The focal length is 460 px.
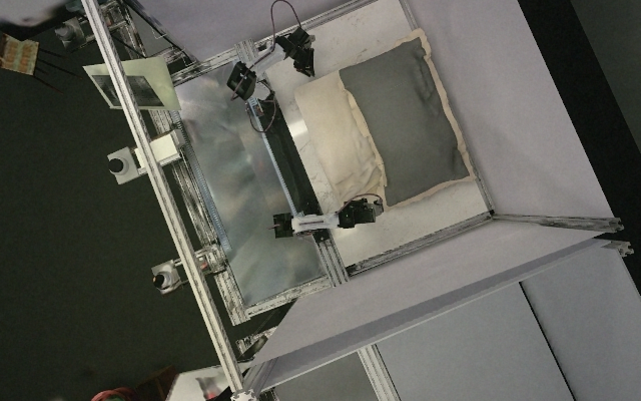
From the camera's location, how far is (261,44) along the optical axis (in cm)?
221.7

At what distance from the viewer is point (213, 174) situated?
7.161ft

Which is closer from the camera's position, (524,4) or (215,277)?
(215,277)

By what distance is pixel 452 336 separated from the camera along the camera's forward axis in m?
2.07

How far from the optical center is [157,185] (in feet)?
3.86

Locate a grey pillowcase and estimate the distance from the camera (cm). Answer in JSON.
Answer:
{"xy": [423, 139], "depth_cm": 190.9}

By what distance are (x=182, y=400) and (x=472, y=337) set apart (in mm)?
1271

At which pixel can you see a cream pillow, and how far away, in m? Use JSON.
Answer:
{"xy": [334, 138], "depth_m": 2.039}

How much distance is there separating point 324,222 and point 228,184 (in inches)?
26.37

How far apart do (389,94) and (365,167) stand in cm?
34.2

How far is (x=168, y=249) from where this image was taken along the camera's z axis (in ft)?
9.79

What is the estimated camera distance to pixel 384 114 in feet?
6.32

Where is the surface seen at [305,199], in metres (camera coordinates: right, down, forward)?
(-0.068, -0.002, 2.143)

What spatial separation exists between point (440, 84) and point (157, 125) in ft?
4.41

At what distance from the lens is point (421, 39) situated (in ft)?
6.30

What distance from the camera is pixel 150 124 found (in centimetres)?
301.9

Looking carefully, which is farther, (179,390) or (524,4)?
(524,4)

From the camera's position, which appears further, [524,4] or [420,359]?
[524,4]

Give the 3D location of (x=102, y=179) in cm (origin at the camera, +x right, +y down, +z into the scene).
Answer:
(-145.2, -13.7, 303.7)
